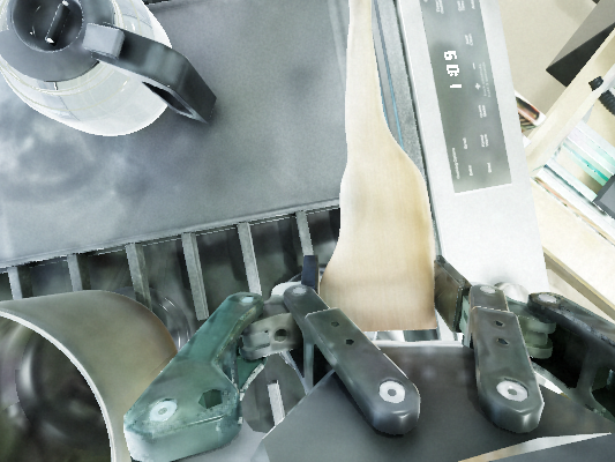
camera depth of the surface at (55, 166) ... 13.2 inches
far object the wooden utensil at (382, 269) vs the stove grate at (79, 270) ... The stove grate
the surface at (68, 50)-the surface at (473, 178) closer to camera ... The surface at (68, 50)
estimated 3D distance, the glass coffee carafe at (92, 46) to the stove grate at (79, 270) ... 8.3 inches
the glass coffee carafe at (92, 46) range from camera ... 9.1 inches
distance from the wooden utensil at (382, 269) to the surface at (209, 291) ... 11.0 inches
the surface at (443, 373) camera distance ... 3.2 inches
